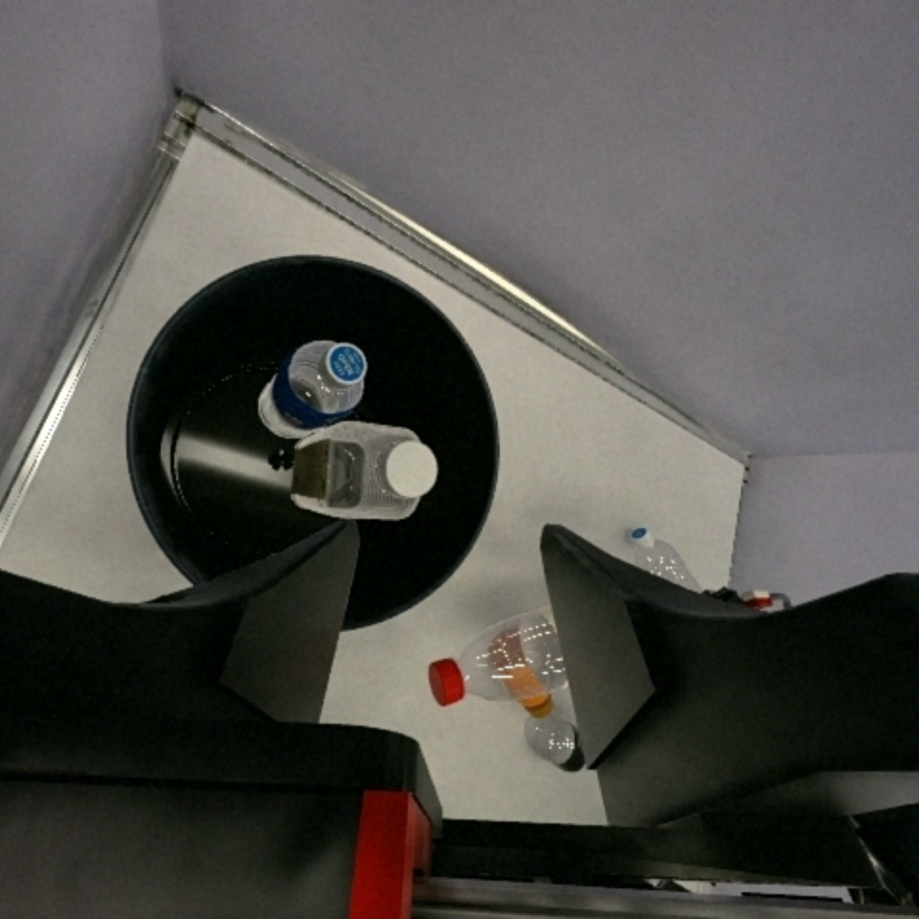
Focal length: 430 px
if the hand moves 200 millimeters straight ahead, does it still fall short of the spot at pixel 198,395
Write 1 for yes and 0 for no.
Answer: 1
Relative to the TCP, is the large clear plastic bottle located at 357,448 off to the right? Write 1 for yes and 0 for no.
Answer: 0
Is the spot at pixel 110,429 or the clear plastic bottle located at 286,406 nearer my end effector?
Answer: clear plastic bottle located at 286,406
